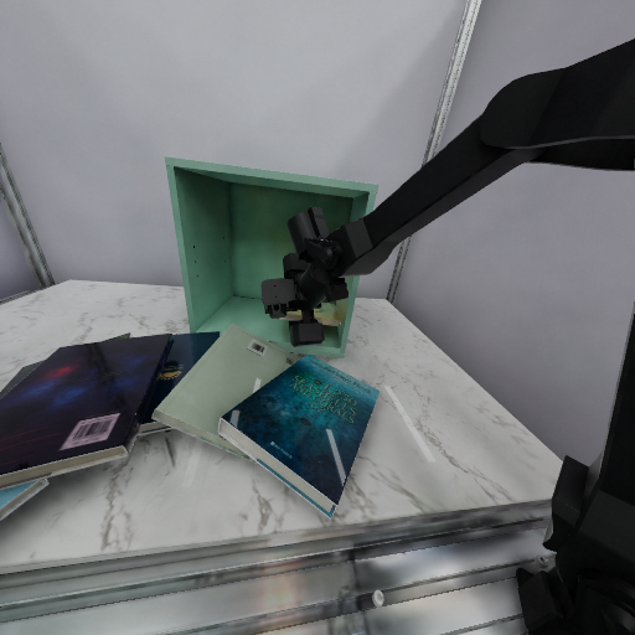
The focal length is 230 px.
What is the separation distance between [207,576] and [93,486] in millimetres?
160

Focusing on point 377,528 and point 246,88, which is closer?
point 377,528

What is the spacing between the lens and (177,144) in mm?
641

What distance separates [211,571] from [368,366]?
38.5cm

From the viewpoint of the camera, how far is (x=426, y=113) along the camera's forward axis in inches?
27.49

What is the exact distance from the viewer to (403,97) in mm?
672

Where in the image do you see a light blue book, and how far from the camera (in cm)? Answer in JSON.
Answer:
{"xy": [9, 502], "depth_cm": 18.7}

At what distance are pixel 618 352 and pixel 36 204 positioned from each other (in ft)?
4.395

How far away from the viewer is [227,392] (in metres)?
0.318

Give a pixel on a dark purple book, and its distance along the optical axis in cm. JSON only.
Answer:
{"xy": [67, 395], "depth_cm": 26.3}

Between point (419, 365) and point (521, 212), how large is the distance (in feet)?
1.246

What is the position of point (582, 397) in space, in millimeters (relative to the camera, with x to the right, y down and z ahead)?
(426, 129, 364)

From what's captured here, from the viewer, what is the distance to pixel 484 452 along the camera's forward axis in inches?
13.53

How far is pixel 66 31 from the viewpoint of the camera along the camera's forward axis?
52.3 cm

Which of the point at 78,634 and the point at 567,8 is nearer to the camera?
the point at 78,634

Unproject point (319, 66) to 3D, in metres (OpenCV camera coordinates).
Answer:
(0.005, -0.681, 0.614)

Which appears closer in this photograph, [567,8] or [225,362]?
[225,362]

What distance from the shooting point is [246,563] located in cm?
20.8

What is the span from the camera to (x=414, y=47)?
628 mm

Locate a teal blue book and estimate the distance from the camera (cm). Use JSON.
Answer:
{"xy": [297, 448], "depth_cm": 25.0}
